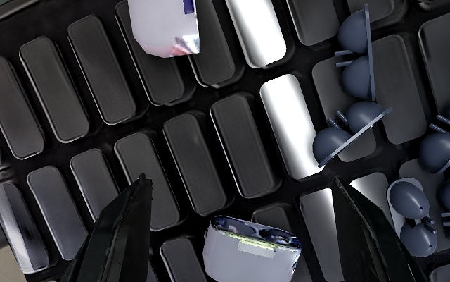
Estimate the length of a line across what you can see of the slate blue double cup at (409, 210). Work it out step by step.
True size ~ 4.6 cm
Edge pixels: (400, 178), (423, 256)
Size in pixels = sqrt((423 - 400)**2 + (256 - 178)**2) = 81 px
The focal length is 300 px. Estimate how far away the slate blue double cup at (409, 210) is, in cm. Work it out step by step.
Distance from the camera = focal length * true size / size in pixels = 300 * 4.6 / 81 = 17.0 cm
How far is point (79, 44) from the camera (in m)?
0.175
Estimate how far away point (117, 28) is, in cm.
18.2
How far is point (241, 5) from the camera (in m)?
0.168
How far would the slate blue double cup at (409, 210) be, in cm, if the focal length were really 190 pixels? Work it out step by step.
Distance from the camera = focal length * true size / size in pixels = 190 * 4.6 / 81 = 10.8 cm
